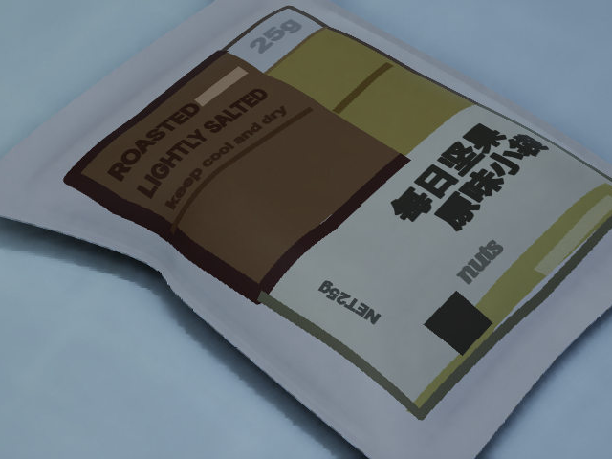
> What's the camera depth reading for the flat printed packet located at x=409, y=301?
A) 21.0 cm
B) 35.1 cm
B) 35.1 cm
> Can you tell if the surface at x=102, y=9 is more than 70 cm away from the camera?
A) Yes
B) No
B) No
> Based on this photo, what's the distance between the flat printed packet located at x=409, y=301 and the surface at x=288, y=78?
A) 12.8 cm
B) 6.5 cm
B) 6.5 cm
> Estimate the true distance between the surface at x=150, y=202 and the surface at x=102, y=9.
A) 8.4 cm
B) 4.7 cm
A) 8.4 cm
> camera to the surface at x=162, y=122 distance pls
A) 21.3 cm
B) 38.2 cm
B) 38.2 cm
